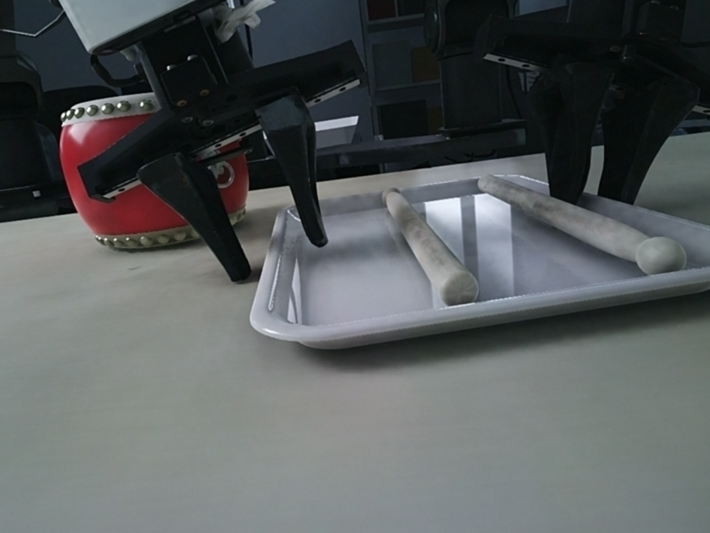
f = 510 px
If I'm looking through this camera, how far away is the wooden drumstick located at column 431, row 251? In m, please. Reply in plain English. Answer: The wooden drumstick located at column 431, row 251 is at a depth of 0.214 m.
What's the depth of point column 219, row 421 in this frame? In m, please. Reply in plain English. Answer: Point column 219, row 421 has a depth from the camera of 0.145 m.
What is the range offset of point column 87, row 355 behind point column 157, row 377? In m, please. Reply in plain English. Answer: Relative to point column 157, row 377, point column 87, row 355 is further back by 0.027 m.
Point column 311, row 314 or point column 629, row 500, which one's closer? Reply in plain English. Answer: Of point column 629, row 500 and point column 311, row 314, the one in front from the camera's view is point column 629, row 500.
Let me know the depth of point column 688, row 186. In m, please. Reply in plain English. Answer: The depth of point column 688, row 186 is 0.353 m.
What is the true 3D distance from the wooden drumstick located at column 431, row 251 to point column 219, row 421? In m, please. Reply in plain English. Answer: The wooden drumstick located at column 431, row 251 and point column 219, row 421 are 0.111 m apart.
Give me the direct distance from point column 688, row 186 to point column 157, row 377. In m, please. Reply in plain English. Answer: The vector from point column 688, row 186 to point column 157, row 377 has a length of 0.361 m.
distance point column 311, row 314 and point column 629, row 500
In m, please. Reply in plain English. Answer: The Euclidean distance from point column 311, row 314 to point column 629, row 500 measures 0.130 m.
